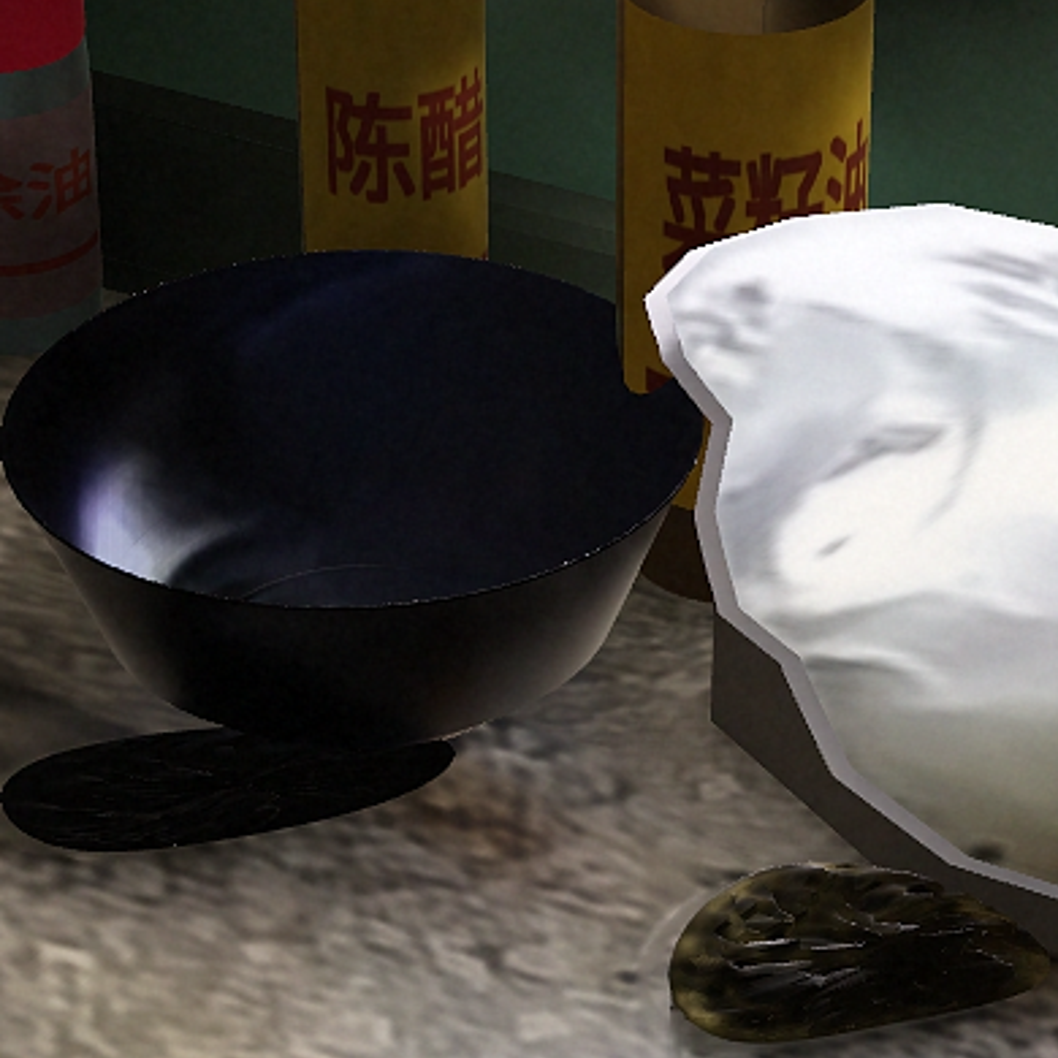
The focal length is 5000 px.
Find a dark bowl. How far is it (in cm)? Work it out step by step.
Pixel: (307, 530)
Opposite edges: (16, 499), (675, 499)
Apparent span = 675 - 16 = 659 px
True span: about 20.0 cm
Distance from the camera = focal length * true span / apparent span = 5000 * 20.0 / 659 = 151.7 cm
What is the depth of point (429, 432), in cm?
162.1
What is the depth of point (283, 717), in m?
1.48
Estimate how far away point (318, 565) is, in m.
1.61
